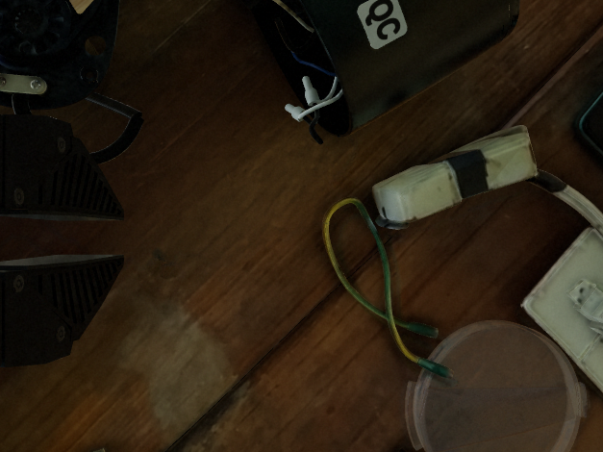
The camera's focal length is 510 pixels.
Can you tell how far the white extension cord seen at [587, 206] is from the camera, in cm? Roughly is fine.
34
Please report the distance between the lens and the cream switch plate seen at [589, 315]. Answer in cm. Roughly is fine.
35
Let me know whether the clear plastic lid seen at [502, 429] is farther from the camera than 20 cm.
yes
